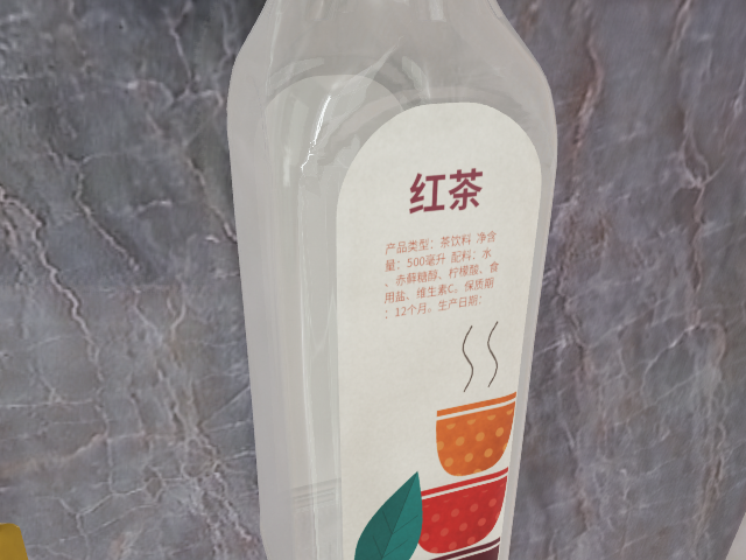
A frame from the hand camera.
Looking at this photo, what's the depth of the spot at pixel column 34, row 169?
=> I'd estimate 15.4 centimetres.
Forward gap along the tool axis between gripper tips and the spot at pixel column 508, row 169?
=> 4.6 centimetres along the approach axis.
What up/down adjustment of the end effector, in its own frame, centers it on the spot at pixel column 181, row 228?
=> Move 1.7 centimetres up.
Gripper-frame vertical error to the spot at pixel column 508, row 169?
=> The gripper should go 4.1 centimetres up.
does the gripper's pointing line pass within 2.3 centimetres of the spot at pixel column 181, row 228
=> No
